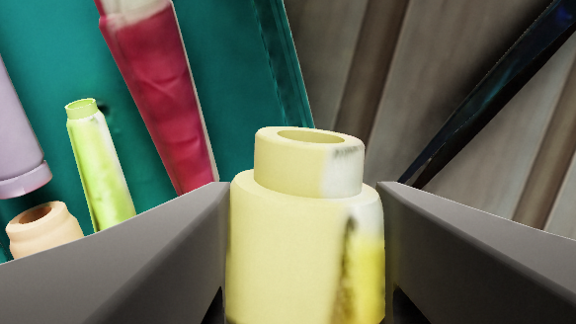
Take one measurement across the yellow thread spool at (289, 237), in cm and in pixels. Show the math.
Physical size ≈ 1.9 cm
Opposite edges: (227, 237), (384, 237)
Size in pixels = 384 - 227 = 157 px
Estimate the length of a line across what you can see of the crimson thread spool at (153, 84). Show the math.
Physical size ≈ 1.4 cm
Opposite edges: (131, 93), (191, 71)
Size in pixels = √((191 - 131)² + (93 - 71)²) = 64 px
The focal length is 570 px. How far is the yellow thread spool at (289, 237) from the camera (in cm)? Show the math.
Distance from the camera = focal length × physical size / size in pixels = 570 × 1.9 / 157 = 6.9 cm
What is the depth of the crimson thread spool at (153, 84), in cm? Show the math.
Distance from the camera = focal length × physical size / size in pixels = 570 × 1.4 / 64 = 12.5 cm
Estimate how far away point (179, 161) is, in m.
0.131
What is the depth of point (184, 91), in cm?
12.7
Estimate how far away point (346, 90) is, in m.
0.152
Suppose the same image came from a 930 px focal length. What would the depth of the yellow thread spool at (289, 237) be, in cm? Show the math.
Distance from the camera = focal length × physical size / size in pixels = 930 × 1.9 / 157 = 11.3 cm
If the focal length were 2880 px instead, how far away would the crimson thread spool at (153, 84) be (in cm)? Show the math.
Distance from the camera = focal length × physical size / size in pixels = 2880 × 1.4 / 64 = 63.0 cm
